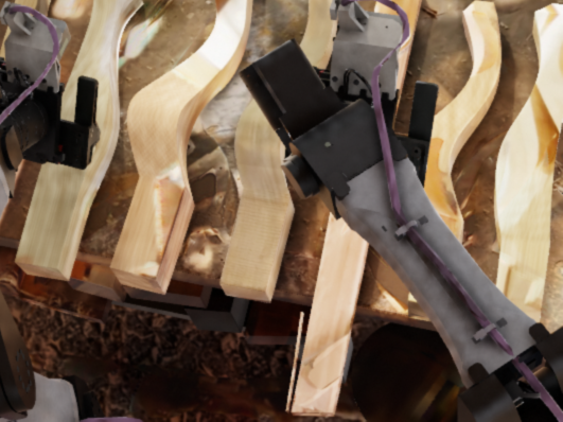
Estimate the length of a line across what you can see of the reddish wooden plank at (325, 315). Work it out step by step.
True size ≈ 4.8 cm
Edges: (310, 313), (353, 321)
Size in pixels = √((353 − 310)² + (321 − 313)²) = 44 px
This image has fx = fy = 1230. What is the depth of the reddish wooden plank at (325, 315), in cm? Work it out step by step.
Distance = focal length × true size / size in pixels = 1230 × 4.8 / 44 = 134.2 cm
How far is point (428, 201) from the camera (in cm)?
91.5
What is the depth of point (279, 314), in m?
1.586
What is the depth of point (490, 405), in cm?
84.0
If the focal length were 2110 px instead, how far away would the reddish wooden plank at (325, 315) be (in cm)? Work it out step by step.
Distance = focal length × true size / size in pixels = 2110 × 4.8 / 44 = 230.2 cm
